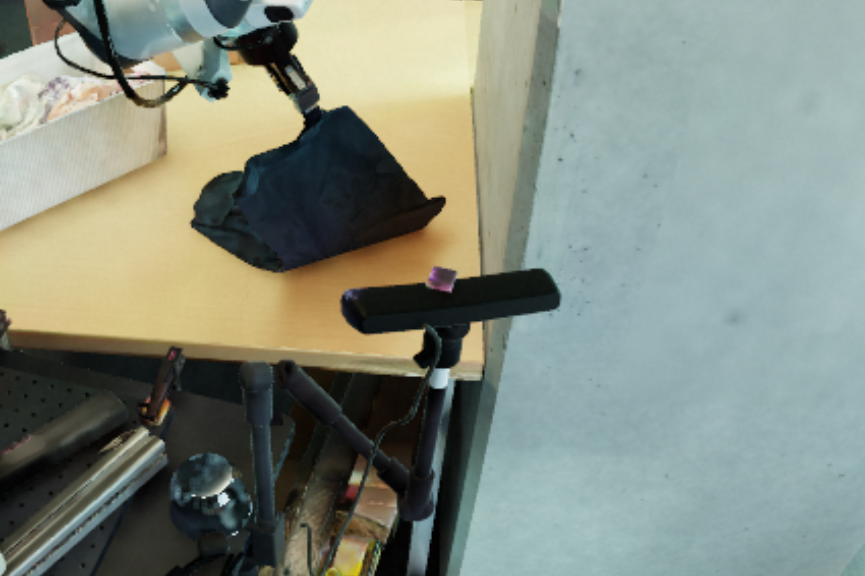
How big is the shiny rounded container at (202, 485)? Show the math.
Physical size ≈ 8.6 cm
Edge pixels: (170, 497), (250, 497)
Apparent size = 250 − 170 = 80 px
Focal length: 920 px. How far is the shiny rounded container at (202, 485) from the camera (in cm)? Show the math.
Distance from the camera = focal length × physical size / apparent size = 920 × 8.6 / 80 = 98.9 cm
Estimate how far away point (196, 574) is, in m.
0.928
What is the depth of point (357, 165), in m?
1.217
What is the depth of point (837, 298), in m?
1.093
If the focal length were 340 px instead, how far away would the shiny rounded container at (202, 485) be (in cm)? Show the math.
Distance from the camera = focal length × physical size / apparent size = 340 × 8.6 / 80 = 36.5 cm
